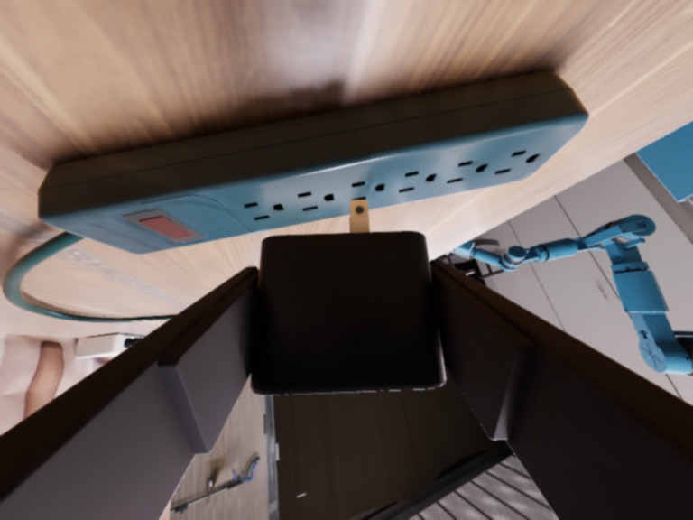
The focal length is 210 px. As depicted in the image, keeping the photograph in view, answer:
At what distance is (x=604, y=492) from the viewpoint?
2.4 cm

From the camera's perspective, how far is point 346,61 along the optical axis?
0.086 m

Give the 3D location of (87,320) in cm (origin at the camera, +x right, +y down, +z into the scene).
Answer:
(-41.4, 9.6, 32.8)

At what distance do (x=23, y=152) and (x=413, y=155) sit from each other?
7.13 inches

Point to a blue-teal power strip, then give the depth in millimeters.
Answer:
(231, 181), 92 millimeters

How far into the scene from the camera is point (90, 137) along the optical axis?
0.095m

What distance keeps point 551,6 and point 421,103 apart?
5.4 cm

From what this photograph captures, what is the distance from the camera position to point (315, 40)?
3.06 inches

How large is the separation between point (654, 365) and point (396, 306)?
108.2 cm

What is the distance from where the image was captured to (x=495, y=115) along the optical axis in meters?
0.094

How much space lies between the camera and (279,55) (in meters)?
0.080

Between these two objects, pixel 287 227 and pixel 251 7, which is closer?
pixel 251 7

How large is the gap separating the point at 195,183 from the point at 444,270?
0.108m

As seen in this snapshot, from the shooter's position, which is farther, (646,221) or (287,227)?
(646,221)

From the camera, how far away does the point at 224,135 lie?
101 millimetres

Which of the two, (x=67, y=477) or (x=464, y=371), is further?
(x=464, y=371)

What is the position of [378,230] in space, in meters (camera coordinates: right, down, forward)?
(0.038, -0.034, 0.241)

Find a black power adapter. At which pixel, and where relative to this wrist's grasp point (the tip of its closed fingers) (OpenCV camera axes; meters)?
[309,294], offset (-0.010, -0.003, -0.018)

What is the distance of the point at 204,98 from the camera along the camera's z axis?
0.089 m
